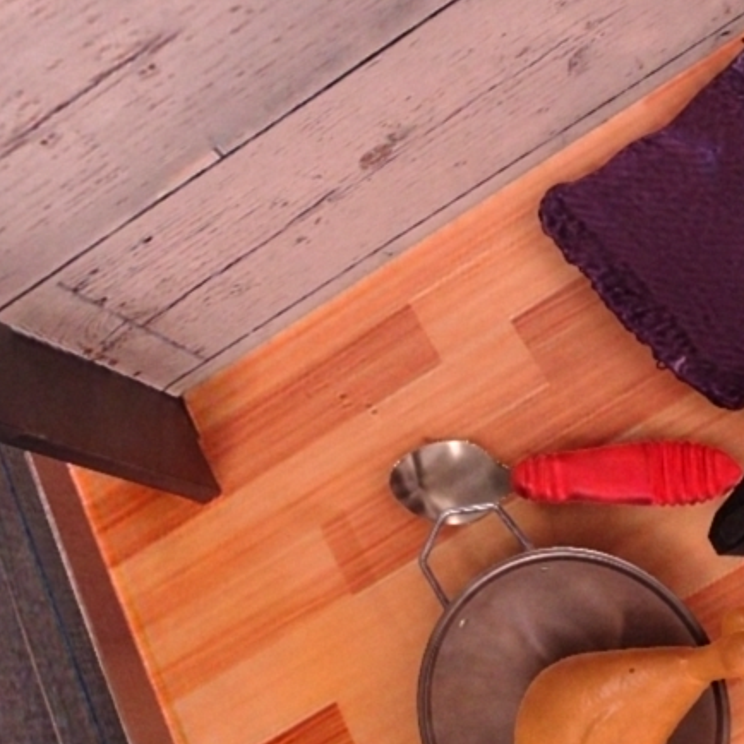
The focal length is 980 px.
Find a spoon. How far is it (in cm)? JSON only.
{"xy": [455, 467], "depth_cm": 37.3}
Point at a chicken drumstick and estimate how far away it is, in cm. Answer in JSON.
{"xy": [582, 720], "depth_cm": 29.9}
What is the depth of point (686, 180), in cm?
36.4
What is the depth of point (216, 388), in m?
0.41
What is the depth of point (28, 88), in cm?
23.9
